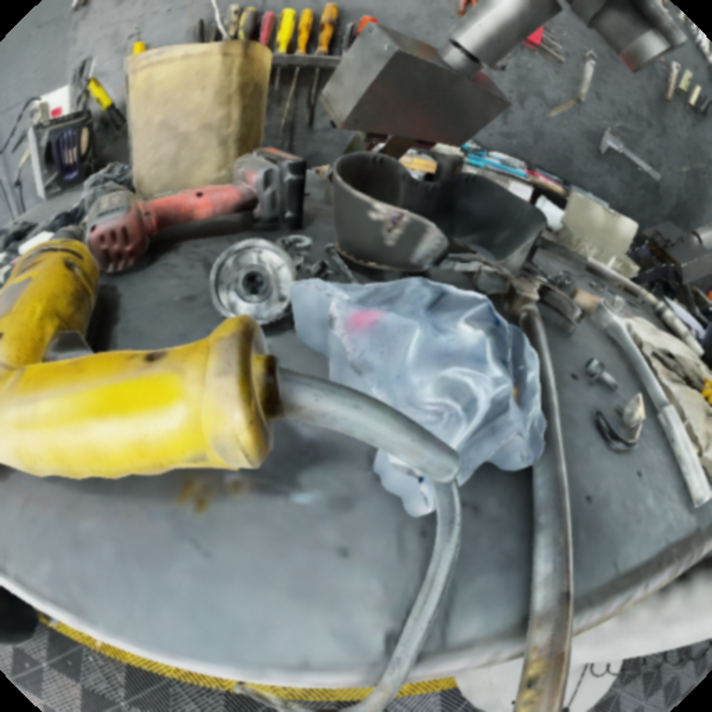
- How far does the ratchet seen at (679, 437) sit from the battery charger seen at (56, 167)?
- 0.939 metres
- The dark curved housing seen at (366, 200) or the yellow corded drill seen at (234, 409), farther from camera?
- the dark curved housing
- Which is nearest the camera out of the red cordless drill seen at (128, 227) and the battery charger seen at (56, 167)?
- the red cordless drill
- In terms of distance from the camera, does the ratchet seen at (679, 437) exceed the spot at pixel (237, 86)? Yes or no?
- no
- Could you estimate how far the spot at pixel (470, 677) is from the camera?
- 0.495 metres
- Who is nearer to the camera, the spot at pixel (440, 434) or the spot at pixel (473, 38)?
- the spot at pixel (440, 434)
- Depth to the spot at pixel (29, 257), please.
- 0.126 metres
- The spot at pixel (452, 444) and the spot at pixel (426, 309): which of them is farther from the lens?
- the spot at pixel (426, 309)
